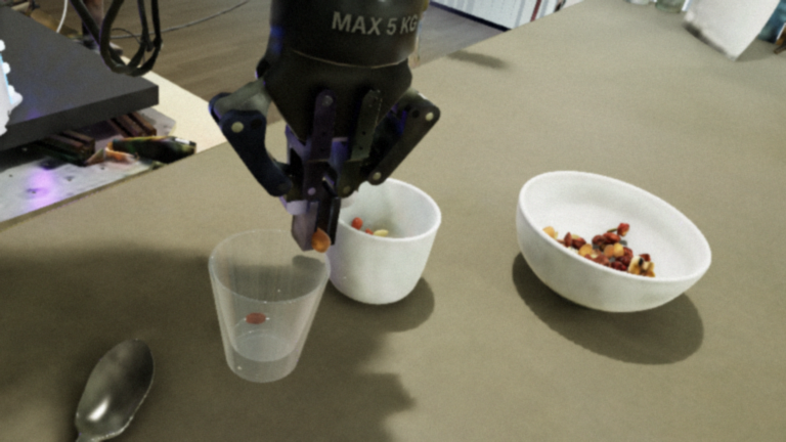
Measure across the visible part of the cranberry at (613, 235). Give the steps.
Physical span ≈ 3.6 cm
Edge pixels: (593, 245), (629, 228)
Apparent span = √((629 − 593)² + (245 − 228)²) = 40 px
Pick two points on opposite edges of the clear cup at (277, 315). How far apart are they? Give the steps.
Physical span ≈ 9.8 cm
Edge pixels: (261, 229), (289, 372)
Apparent span = √((289 − 261)² + (372 − 229)²) = 146 px
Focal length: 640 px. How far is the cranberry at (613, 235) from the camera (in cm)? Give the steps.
Depth = focal length × physical span ÷ apparent span = 640 × 3.6 ÷ 40 = 57.6 cm
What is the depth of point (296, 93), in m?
0.32
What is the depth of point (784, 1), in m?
1.50
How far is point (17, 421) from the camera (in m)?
0.38
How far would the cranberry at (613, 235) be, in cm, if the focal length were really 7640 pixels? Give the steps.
Depth = focal length × physical span ÷ apparent span = 7640 × 3.6 ÷ 40 = 687.6 cm
